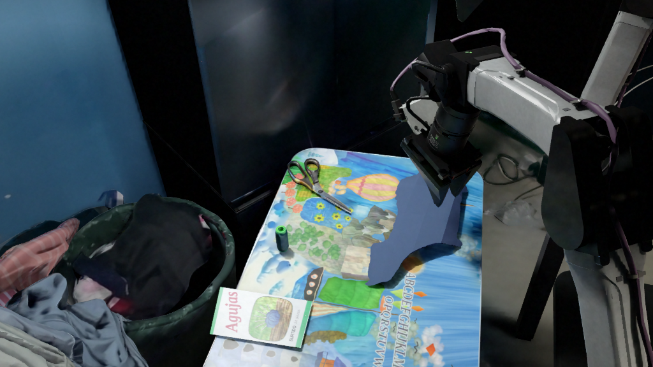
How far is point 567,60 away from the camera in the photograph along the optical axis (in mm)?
1788

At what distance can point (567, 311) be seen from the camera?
3.288 feet

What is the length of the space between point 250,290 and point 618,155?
592 millimetres

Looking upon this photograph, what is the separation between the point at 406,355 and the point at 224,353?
0.273 meters

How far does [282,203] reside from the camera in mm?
1085

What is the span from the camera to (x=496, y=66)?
2.194 ft

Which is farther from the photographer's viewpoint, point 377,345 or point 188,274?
point 188,274

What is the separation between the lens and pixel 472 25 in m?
2.024

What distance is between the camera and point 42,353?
2.571 feet

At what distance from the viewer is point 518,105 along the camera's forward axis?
618mm

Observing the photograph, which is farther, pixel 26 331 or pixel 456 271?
pixel 456 271

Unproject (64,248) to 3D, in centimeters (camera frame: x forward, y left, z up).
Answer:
(114.0, 53.3, -13.2)

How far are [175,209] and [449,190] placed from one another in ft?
2.091

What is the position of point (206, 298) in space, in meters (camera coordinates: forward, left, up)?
(1.103, 0.235, -0.226)

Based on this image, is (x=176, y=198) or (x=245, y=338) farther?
(x=176, y=198)

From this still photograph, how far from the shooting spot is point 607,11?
1648mm

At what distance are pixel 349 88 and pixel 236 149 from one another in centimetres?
31.4
